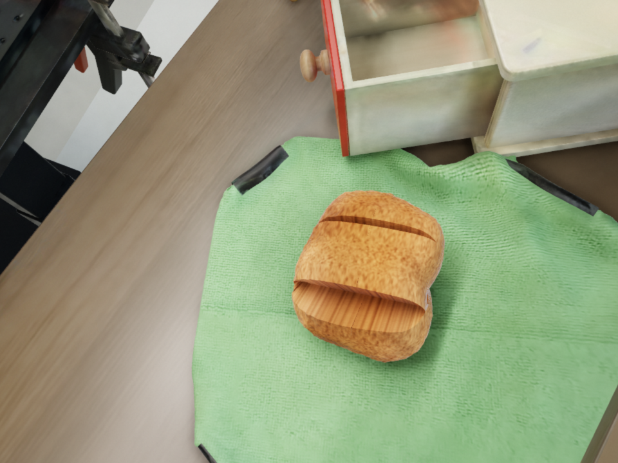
**Tell me which of the brown rounded block at (393, 249) and the spot at (40, 170) is more distant from the lens.
1. the brown rounded block at (393, 249)
2. the spot at (40, 170)**
2.

**Give me the depth of the spot at (110, 366).
1. 9.7 inches
2. 15.7 inches**
2.

**Compute the norm of the vector from the spot at (289, 384) to the brown rounded block at (393, 249).
1. 4.8 inches
2. 2.3 inches**
1.

